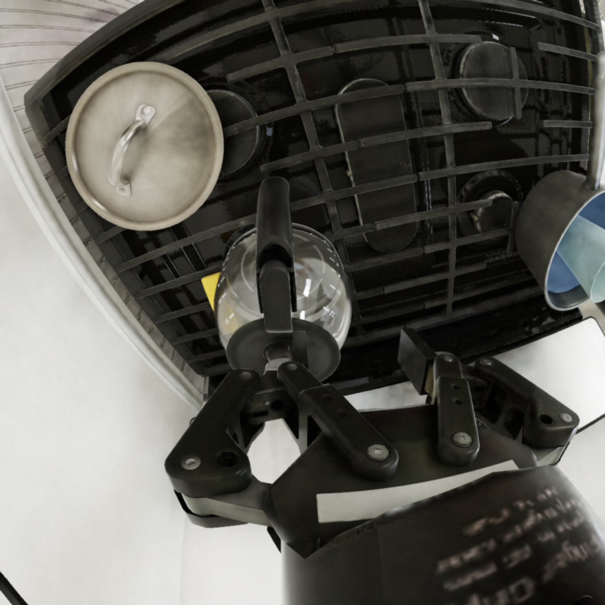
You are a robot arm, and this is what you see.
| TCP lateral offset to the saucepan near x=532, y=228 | right by 261 mm |
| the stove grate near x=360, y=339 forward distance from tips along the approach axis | 270 mm |
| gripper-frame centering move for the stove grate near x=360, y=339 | right by 72 mm and down by 125 mm |
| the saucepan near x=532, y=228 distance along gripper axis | 137 mm |
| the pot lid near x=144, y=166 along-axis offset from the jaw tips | 134 mm |
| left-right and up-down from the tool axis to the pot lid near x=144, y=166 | left by 187 mm and up by 129 mm |
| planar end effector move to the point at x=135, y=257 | left by 264 mm and up by 20 mm |
